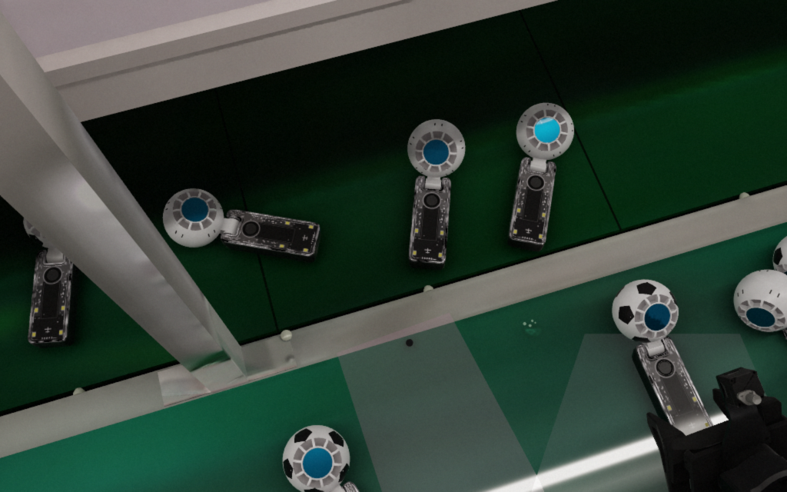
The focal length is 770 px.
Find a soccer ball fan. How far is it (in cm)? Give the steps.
Pixel: (313, 459)
Opposite edges: (282, 458), (349, 458)
Span in pixels = 349 − 282 = 67 px
Actual span ≈ 6.4 cm
Depth = focal length × actual span / span in pixels = 770 × 6.4 / 67 = 73.6 cm
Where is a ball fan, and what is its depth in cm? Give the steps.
Pixel: (430, 218)
Opposite edges: (436, 119), (436, 269)
Span in pixels = 269 − 119 = 150 px
Actual span ≈ 16.7 cm
Depth = focal length × actual span / span in pixels = 770 × 16.7 / 150 = 85.7 cm
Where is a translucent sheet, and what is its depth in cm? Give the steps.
Pixel: (426, 423)
Opposite edges: (367, 448), (497, 401)
Span in pixels = √((497 − 367)² + (448 − 401)²) = 138 px
Actual span ≈ 14.3 cm
Depth = focal length × actual span / span in pixels = 770 × 14.3 / 138 = 79.8 cm
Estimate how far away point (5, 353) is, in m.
0.832
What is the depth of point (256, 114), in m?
0.947
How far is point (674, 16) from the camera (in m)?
1.002
